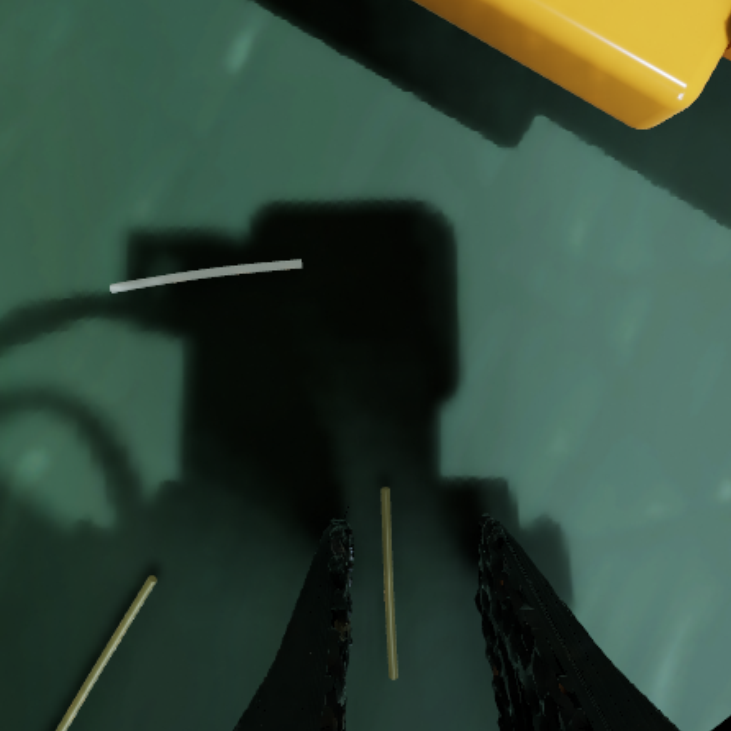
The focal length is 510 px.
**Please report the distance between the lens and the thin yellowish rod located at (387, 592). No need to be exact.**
12 cm.

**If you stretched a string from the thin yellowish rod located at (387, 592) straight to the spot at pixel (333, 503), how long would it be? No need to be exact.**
2 cm.

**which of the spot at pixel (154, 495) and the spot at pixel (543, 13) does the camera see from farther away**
The spot at pixel (154, 495).

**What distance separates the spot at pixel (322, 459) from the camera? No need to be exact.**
12 cm.

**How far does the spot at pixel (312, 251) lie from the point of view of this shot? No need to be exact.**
11 cm.

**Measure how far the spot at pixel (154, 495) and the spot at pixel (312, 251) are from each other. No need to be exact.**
6 cm.

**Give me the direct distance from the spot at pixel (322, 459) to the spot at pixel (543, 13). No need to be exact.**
9 cm.

